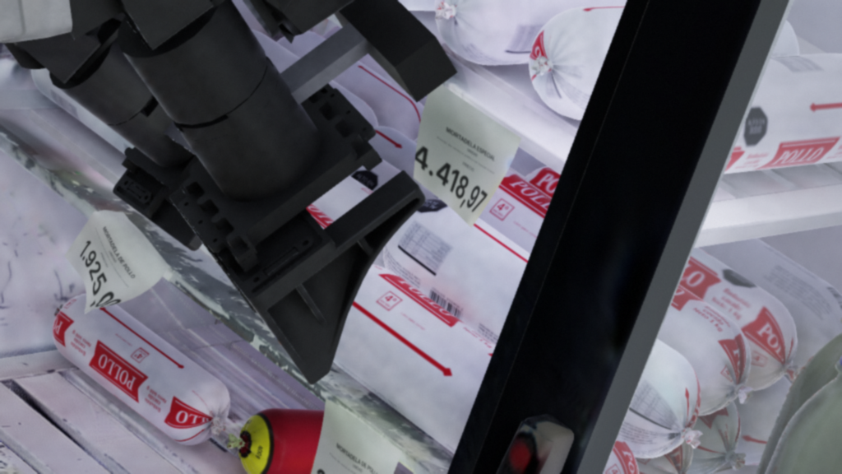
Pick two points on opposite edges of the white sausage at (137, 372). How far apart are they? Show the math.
True size ≈ 6.1 cm
Edges: (119, 398), (163, 339)
Size in pixels = √((163 − 119)² + (398 − 339)²) = 74 px
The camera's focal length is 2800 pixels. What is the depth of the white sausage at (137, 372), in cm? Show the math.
Distance = focal length × true size / size in pixels = 2800 × 6.1 / 74 = 230.8 cm
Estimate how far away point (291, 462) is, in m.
2.257
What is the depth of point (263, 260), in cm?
138.3
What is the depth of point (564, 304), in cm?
161.5
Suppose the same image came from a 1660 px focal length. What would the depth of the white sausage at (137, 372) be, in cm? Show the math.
Distance = focal length × true size / size in pixels = 1660 × 6.1 / 74 = 136.8 cm
